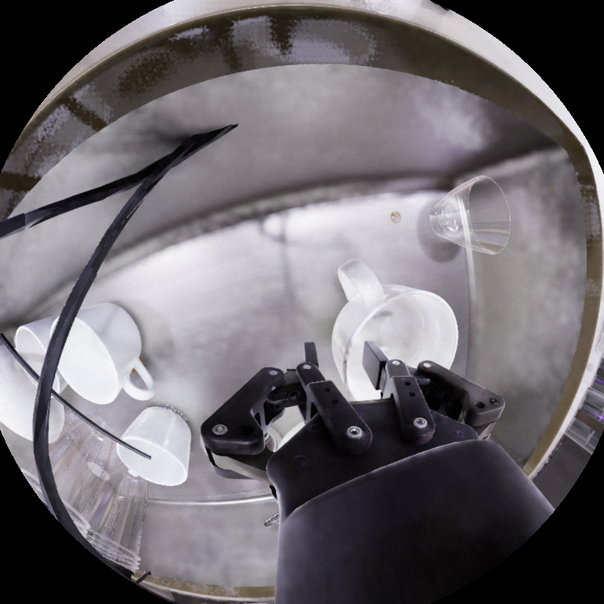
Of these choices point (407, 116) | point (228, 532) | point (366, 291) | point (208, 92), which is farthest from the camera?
point (228, 532)

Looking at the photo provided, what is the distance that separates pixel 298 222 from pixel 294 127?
11.7cm

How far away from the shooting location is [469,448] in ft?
0.10

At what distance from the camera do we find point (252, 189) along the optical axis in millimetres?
148

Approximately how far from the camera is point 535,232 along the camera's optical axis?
131mm

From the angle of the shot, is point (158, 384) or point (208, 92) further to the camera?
point (158, 384)

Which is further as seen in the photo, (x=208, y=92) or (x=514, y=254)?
(x=514, y=254)

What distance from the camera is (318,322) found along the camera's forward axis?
0.23 metres

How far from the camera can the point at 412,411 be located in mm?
72

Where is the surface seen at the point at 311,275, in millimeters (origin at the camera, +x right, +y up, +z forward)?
(9, 25, 214)

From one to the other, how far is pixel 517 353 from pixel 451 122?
0.27m

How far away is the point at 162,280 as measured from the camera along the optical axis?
18.9 cm

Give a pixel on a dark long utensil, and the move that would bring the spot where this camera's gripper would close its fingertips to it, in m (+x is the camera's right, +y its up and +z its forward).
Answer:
[119, 441], offset (-0.216, -0.105, -0.022)

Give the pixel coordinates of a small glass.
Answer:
[460,210]

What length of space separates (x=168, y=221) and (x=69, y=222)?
0.09 meters

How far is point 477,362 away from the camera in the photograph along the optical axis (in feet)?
0.85

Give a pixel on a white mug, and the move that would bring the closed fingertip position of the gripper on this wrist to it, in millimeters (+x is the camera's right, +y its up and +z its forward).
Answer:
(112,340), offset (-186, 7, -28)

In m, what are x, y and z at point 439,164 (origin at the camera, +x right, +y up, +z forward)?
(0.129, 0.129, 0.158)

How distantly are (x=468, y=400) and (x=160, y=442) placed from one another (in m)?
0.26

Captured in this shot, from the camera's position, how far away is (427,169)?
171 mm
